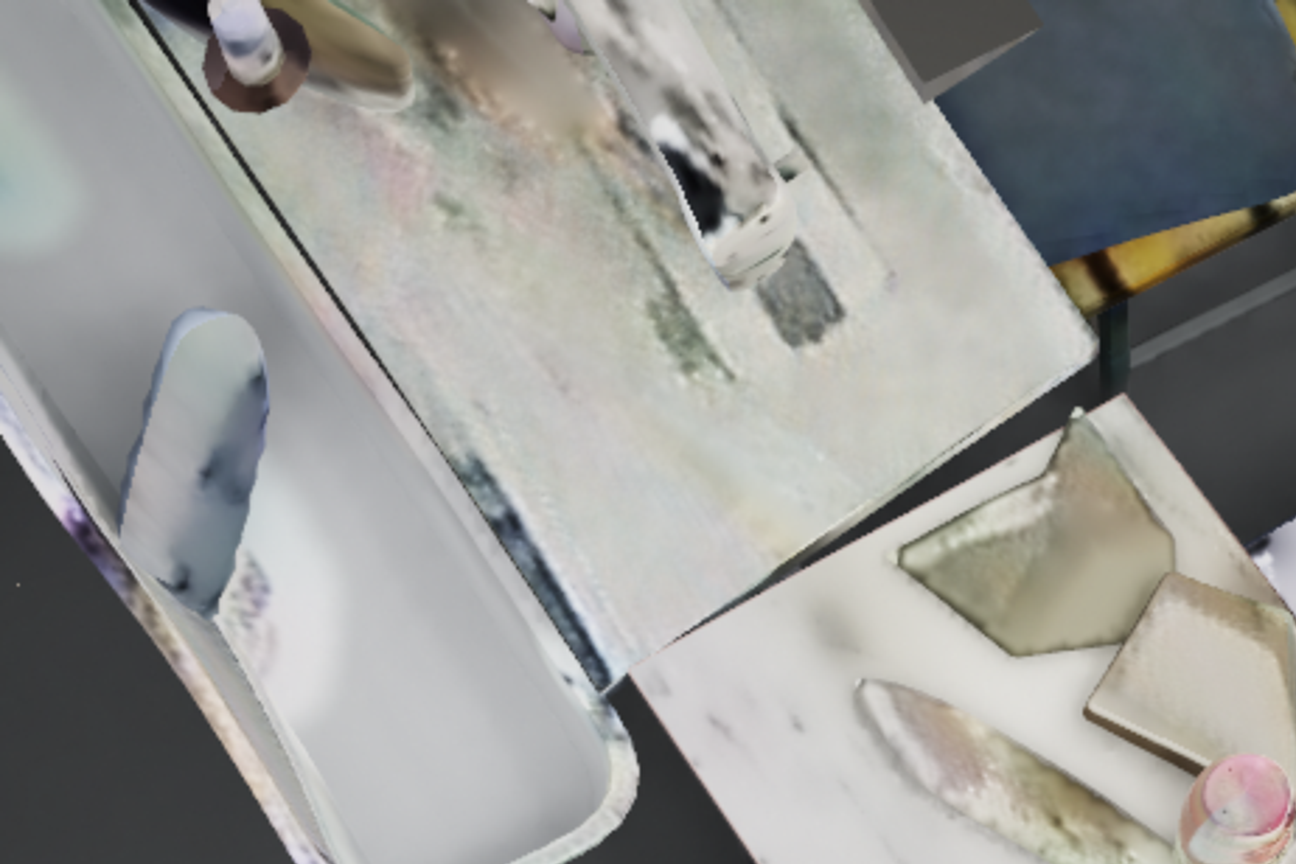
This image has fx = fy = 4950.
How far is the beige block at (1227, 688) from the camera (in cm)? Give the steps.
Physical size ≈ 16.1 cm
Edge pixels: (1119, 650), (1295, 713)
Apparent size = √((1295 - 1119)² + (713 - 650)²) = 187 px
Distance from the camera = focal length · physical size / apparent size = 4950 · 16.1 / 187 = 426.2 cm
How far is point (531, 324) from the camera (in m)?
4.43
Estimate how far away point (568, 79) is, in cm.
449.1
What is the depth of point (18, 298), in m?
4.62
